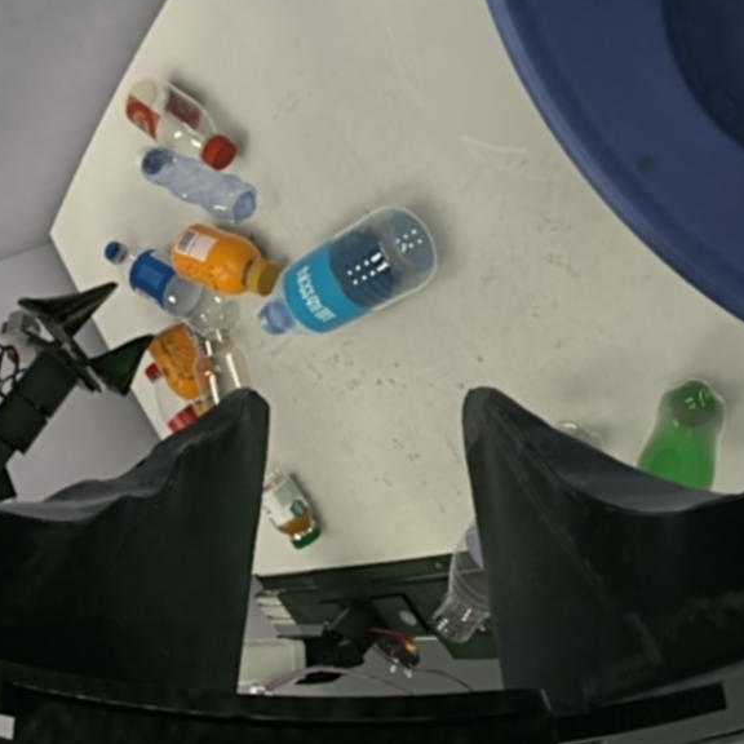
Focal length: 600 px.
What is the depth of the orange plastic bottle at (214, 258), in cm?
64.2
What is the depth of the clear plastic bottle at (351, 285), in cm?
51.5
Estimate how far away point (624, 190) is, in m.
0.142
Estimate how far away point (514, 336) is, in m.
0.488
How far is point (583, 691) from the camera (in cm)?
6.6
